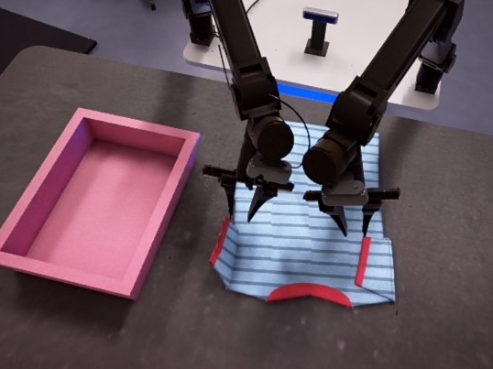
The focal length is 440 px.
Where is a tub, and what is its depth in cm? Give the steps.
Location: (102, 240)
Endpoints: (36, 172), (166, 227)
Size in the image = sqrt((166 - 36)^2 + (227 - 172)^2) = 141 px
Real size: about 27.6 cm
Depth = focal length * real size / size in the image = 440 * 27.6 / 141 = 86.1 cm
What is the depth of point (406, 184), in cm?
98.6
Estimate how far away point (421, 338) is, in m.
0.81
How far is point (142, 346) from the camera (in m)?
0.78
